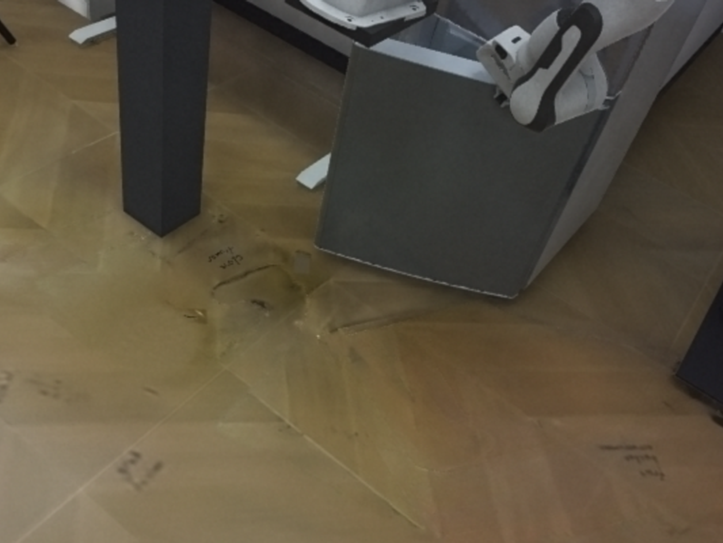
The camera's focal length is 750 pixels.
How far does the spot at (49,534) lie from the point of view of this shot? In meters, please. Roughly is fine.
1.4 m from the camera.
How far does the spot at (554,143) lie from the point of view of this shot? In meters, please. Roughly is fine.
1.6 m from the camera.
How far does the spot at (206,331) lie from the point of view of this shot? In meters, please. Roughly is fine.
1.7 m from the camera.
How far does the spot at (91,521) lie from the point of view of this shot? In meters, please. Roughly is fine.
1.4 m from the camera.
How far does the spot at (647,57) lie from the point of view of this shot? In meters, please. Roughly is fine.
1.6 m from the camera.
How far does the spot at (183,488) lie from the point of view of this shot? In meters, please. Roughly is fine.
1.5 m from the camera.
